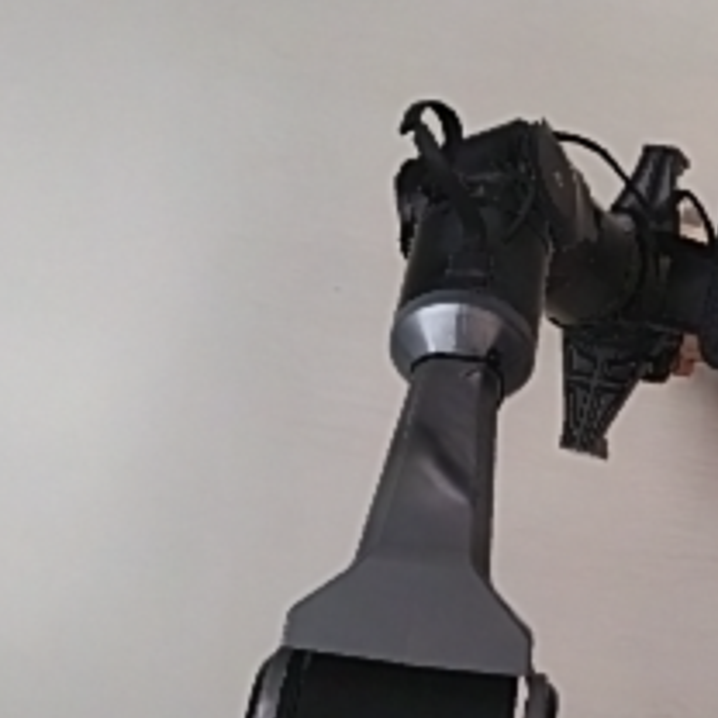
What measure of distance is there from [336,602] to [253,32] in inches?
20.91

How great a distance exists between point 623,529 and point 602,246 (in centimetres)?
24.8

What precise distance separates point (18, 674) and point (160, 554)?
0.340ft

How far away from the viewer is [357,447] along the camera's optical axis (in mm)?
896

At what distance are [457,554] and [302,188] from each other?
0.459 m

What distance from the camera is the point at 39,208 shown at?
94.2cm

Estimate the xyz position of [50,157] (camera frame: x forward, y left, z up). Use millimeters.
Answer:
(947, 184, 122)

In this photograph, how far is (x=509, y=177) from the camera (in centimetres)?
61.2

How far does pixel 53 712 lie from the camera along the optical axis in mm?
893

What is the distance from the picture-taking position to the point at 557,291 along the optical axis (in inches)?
26.62

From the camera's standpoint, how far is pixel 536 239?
1.984 ft

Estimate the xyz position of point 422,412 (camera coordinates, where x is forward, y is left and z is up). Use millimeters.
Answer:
(546, -23, -19)

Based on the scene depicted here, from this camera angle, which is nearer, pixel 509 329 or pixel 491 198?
pixel 509 329

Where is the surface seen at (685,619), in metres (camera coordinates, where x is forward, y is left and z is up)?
(0.856, -0.187, -0.150)

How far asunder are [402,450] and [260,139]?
1.432 feet

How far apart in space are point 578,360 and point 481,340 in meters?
0.216

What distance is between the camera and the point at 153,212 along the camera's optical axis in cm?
93.3

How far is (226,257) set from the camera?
924mm

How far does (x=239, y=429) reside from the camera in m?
0.906
